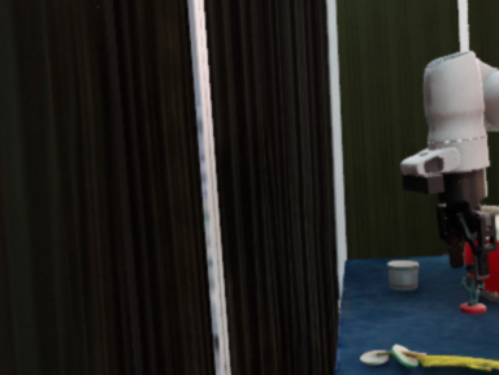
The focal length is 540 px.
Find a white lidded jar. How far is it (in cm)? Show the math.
Position in the image: (403, 281)
Edges: (388, 279), (416, 279)
Size in pixels = 416 - 388 = 28 px
Physical size ≈ 5.2 cm
Distance from the camera = focal length × physical size / size in pixels = 540 × 5.2 / 28 = 100.3 cm
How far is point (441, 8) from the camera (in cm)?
247.5
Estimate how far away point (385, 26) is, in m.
2.51
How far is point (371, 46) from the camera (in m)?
2.52
